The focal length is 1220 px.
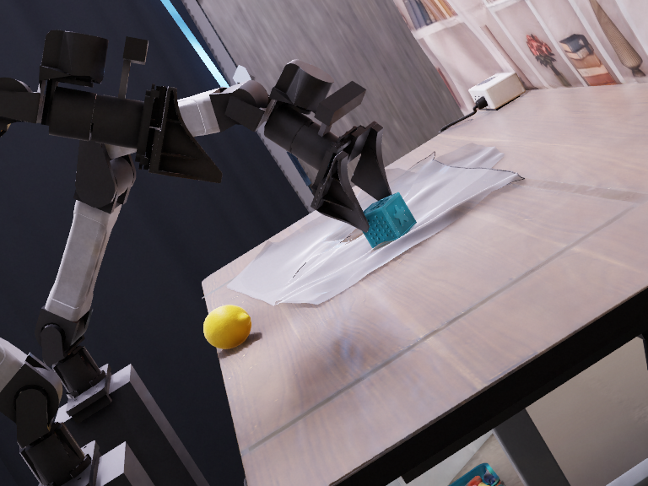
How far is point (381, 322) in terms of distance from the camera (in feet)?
4.499

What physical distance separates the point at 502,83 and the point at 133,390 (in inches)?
36.80

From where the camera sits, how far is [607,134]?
1614 millimetres

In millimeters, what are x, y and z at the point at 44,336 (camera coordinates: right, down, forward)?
(-437, 146, 1901)

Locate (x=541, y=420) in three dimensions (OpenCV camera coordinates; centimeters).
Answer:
(57.3, 46.8, 320.7)

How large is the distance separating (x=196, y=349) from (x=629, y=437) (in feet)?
4.435

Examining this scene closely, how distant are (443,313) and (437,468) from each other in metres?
1.952

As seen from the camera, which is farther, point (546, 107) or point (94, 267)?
point (546, 107)

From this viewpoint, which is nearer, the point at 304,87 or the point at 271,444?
the point at 271,444

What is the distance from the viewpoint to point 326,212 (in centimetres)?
171.6

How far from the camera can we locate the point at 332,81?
5.650ft

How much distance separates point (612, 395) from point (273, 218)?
1.118m

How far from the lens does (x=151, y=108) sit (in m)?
1.403

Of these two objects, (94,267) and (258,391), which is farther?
(94,267)

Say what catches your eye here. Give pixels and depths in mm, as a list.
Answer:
- yellow lemon (226, 329): 1652 mm
- translucent sheet (450, 178): 1940 mm
- white power outlet box (502, 85): 2325 mm

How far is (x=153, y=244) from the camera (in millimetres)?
3548

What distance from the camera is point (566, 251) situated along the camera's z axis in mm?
1228

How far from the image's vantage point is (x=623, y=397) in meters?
3.055
